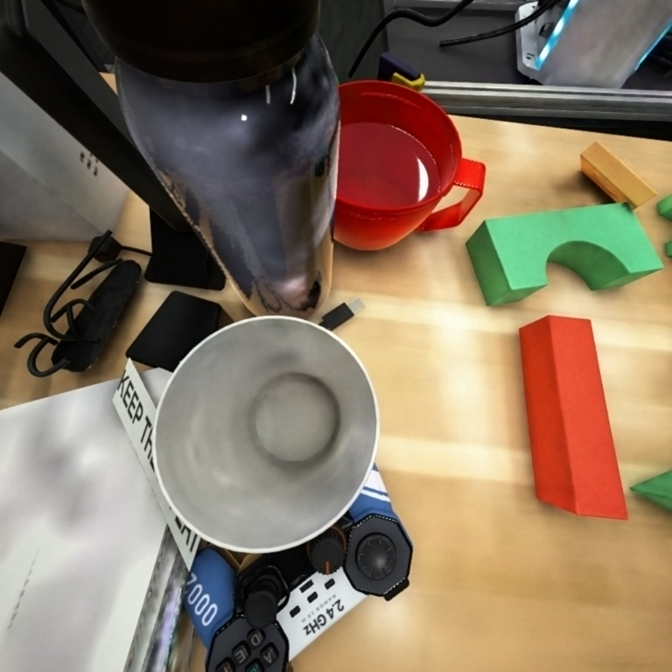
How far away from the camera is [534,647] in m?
0.194

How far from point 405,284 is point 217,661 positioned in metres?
0.301

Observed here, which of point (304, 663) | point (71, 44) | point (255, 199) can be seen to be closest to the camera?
point (255, 199)

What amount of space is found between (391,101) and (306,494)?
329 mm

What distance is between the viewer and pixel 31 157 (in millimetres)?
198

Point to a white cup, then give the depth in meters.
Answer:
(278, 399), 0.233 meters

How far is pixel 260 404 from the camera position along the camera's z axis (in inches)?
9.11

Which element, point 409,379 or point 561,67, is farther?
point 561,67

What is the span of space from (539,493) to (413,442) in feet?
0.348

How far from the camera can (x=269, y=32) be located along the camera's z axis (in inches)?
2.97

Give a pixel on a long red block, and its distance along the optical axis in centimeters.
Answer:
(575, 426), 20.1 centimeters

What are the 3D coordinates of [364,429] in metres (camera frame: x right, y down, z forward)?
(0.015, 0.049, 0.140)

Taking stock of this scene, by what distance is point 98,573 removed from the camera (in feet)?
0.496

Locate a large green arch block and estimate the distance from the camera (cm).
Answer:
(625, 245), 25.0 cm

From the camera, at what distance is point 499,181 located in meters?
0.315

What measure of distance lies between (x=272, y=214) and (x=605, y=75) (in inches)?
22.15

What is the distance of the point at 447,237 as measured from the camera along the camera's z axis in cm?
29.1

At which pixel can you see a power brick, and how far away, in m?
(115, 288), 0.241 m

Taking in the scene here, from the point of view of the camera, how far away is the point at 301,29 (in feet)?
0.264

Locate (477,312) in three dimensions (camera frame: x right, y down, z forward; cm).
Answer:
(14.1, -2.3, 26.7)

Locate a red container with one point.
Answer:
[383,118]

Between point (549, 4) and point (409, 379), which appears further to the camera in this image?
point (549, 4)
